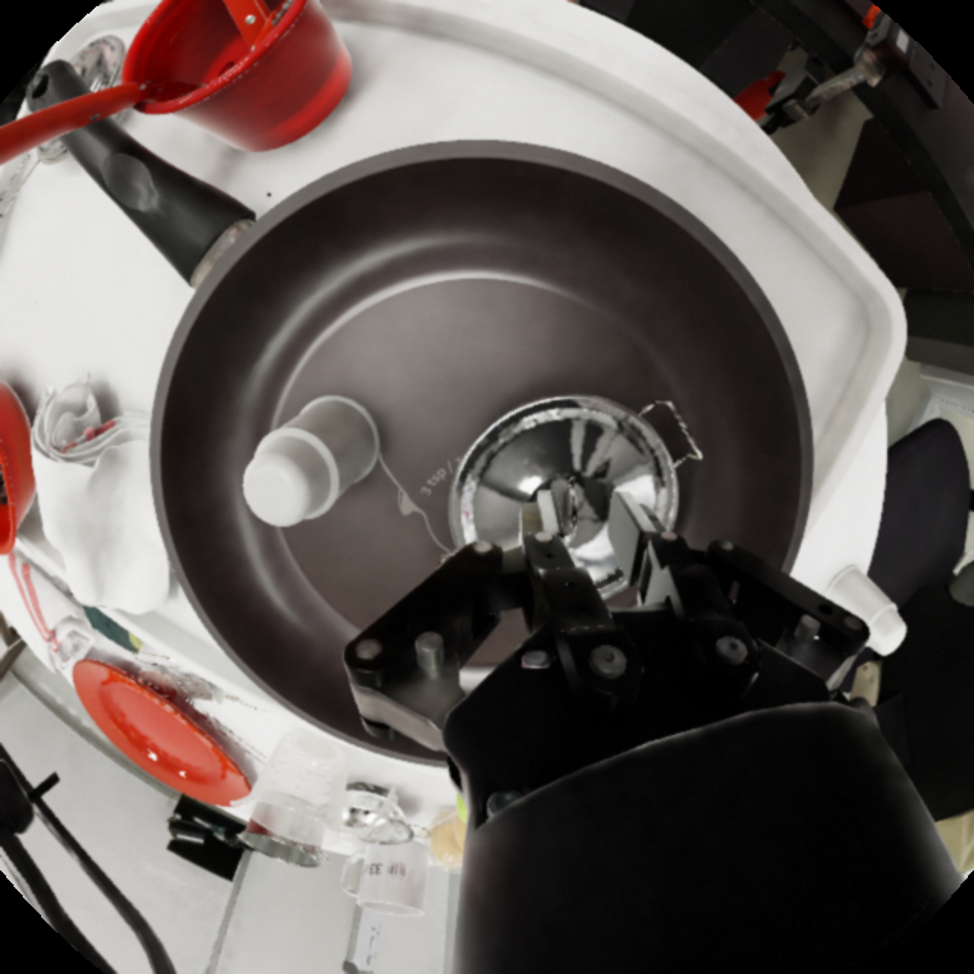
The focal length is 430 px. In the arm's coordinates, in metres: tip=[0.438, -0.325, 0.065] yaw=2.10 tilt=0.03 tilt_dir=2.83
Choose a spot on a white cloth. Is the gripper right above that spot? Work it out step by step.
White cloth: pixel (122, 531)
Going straight down, the gripper lands at: (578, 508)
Error right in the image ≈ -0.282 m
Error up in the image ≈ -0.033 m
Image right, in the arm's axes = (cos(yaw), sin(yaw)) = (cos(2.10), sin(2.10)) = (-0.505, 0.863)
Image up, in the arm's axes = (-sin(yaw), cos(yaw)) = (-0.863, -0.505)
Move = error right × image right + error up × image up = -0.282 × (-0.505, 0.863) + (-0.033) × (-0.863, -0.505) = (0.171, -0.227) m
New position = tip + move = (0.438, -0.325) + (0.171, -0.227) = (0.609, -0.552) m
Length of the move = √(0.171² + (-0.227)²) = 0.284 m
Lined up (within 0.02 m)? 0.284 ≥ 0.02, so no
